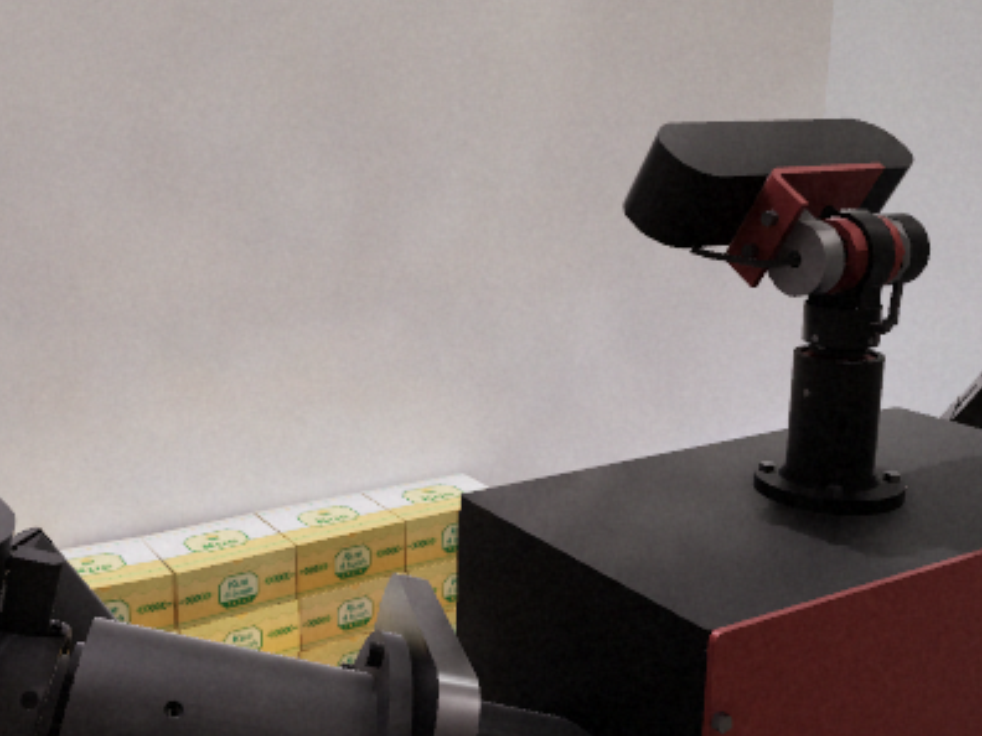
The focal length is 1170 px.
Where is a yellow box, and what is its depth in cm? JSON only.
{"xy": [214, 558], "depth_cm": 130.0}
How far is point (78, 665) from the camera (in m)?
0.454
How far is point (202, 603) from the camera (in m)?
1.285
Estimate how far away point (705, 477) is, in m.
0.577
